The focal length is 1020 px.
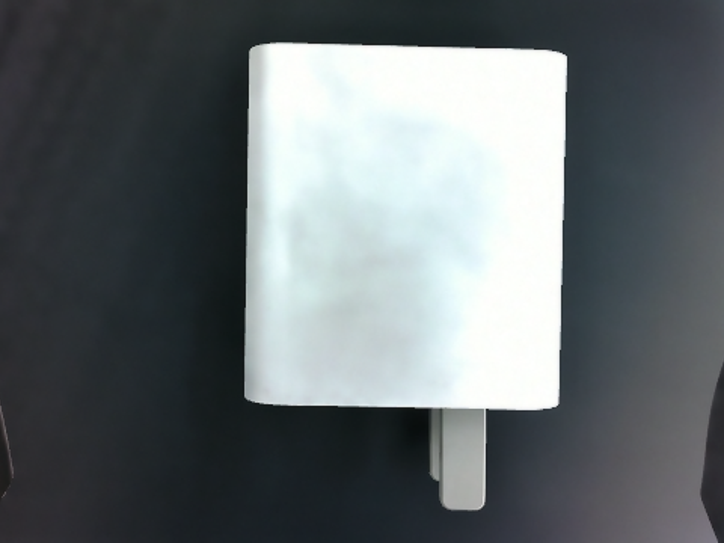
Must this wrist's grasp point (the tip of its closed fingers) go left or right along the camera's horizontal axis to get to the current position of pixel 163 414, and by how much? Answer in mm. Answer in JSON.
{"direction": "left", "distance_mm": 31}

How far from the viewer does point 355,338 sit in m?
0.143

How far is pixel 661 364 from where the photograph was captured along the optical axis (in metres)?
0.173

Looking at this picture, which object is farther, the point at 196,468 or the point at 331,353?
the point at 196,468

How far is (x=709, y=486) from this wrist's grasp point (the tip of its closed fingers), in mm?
41

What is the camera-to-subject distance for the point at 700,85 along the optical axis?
17.1 centimetres

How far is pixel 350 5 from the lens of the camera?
0.168 meters

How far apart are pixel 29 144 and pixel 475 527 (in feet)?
0.322

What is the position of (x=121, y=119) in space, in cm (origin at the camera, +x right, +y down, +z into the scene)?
(-4.0, -2.5, 16.8)

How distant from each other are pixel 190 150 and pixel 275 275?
0.122 ft

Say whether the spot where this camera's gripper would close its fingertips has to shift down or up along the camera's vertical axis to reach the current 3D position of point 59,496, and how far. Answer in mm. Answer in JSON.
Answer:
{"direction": "down", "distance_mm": 25}

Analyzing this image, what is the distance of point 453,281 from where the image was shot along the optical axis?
142 millimetres

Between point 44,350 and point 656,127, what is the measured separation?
0.356ft

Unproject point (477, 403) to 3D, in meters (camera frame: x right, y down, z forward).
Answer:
(0.016, 0.019, 0.144)

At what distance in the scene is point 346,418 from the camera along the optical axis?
0.172 meters

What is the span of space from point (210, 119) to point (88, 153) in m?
0.021

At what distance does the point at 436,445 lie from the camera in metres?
0.164

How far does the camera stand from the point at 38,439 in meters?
0.170

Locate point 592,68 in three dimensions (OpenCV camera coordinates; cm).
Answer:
(3.8, -3.4, 17.0)

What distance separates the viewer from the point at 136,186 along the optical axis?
0.552 ft

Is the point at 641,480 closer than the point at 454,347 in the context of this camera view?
No

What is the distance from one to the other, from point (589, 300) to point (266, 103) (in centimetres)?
6.6

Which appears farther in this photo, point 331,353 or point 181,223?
point 181,223

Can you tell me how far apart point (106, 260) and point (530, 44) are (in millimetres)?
79

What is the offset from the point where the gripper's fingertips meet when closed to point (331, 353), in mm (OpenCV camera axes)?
(-2, -1, 34)
